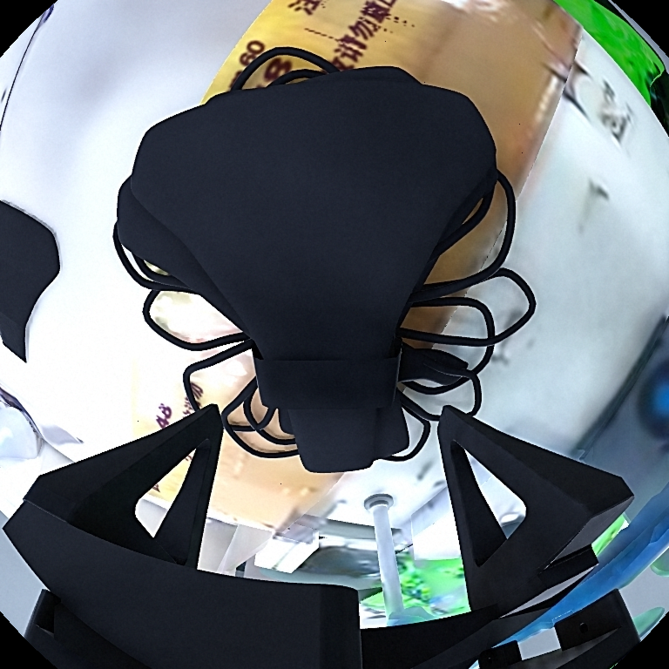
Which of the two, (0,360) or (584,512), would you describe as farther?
(0,360)

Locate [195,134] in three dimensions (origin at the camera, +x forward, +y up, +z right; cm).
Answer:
(9.3, 8.1, -5.6)

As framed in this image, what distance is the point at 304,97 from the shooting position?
9.0cm

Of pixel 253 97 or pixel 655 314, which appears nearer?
pixel 253 97

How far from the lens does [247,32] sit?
0.097 m

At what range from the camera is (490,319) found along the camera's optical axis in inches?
6.46

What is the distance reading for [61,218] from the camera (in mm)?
139

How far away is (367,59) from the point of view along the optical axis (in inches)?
4.24

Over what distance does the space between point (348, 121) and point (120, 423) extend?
28.7 centimetres

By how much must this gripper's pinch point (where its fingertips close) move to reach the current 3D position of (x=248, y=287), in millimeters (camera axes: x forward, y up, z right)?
(10, 54, -35)

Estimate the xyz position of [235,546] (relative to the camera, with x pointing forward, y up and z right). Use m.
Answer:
(0.387, -0.349, -0.163)

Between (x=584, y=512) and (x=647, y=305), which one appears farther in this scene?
(x=647, y=305)

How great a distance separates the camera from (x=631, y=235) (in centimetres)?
15.2

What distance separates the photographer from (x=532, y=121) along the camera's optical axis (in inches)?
4.60

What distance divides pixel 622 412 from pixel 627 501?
11.83 inches

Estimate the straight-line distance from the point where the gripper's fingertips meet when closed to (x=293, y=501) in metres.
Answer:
0.186

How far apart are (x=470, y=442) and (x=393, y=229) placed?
0.277 ft

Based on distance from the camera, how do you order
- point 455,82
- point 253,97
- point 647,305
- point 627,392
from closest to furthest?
point 253,97 < point 455,82 < point 647,305 < point 627,392

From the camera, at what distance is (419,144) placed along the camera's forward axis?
9.8cm

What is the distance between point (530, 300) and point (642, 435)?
0.219 meters

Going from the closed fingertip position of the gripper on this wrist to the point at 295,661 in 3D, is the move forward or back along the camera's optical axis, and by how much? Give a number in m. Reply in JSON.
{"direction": "back", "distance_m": 0.093}

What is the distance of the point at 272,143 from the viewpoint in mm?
98

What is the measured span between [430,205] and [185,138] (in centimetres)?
10.5

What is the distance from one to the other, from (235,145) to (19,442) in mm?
767

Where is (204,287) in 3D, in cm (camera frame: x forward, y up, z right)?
(12.8, 2.2, -6.0)

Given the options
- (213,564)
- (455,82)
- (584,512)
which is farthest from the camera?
(213,564)

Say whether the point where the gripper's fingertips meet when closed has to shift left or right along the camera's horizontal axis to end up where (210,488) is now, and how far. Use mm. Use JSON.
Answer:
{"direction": "left", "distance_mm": 45}
